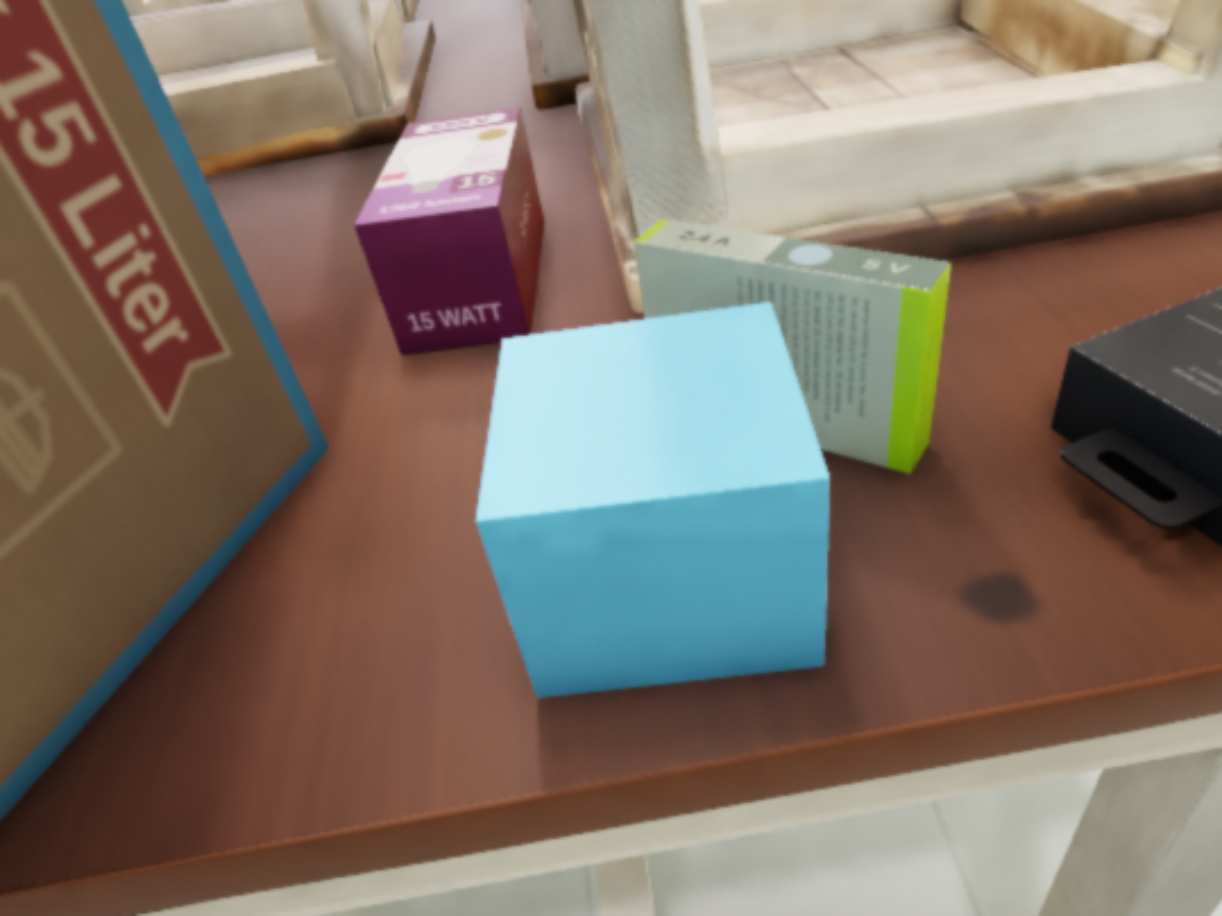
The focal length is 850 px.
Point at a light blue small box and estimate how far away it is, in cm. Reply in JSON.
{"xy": [694, 477], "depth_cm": 20.7}
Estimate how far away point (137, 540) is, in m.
0.279
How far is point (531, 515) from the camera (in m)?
0.205
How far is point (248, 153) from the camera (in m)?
0.659
